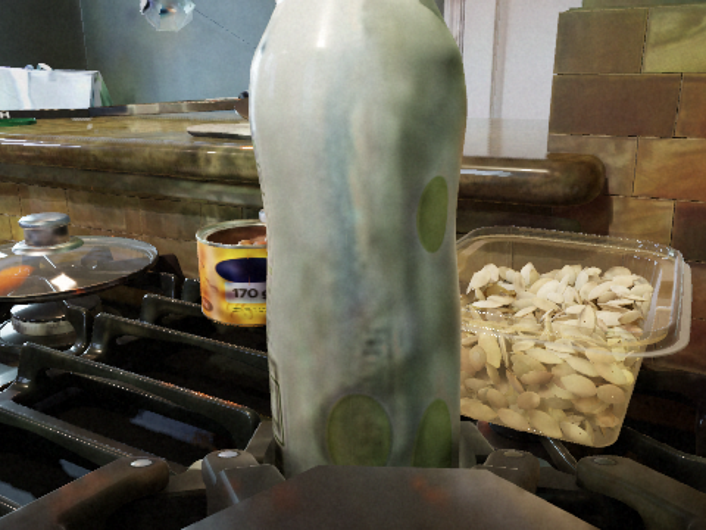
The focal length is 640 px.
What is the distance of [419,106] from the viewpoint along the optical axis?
13.4cm

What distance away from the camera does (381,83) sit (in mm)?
130

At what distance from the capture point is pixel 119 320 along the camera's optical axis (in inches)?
19.05

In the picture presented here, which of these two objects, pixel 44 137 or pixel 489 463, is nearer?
pixel 489 463

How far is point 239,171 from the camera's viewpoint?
636 millimetres

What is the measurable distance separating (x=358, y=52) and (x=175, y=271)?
561 millimetres

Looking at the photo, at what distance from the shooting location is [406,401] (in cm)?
15.1

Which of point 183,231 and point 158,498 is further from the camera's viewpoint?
point 183,231

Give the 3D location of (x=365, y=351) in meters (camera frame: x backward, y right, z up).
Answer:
(-0.146, 0.003, -0.020)

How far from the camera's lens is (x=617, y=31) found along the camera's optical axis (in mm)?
503

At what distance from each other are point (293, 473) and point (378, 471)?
0.355 feet

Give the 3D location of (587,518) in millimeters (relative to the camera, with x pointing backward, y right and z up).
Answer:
(-136, 50, -54)

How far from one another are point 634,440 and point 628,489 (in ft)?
0.752

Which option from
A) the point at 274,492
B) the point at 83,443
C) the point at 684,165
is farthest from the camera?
the point at 684,165

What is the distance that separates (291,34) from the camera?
0.135 m

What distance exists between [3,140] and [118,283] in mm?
390

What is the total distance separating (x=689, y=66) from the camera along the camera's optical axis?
1.590 ft
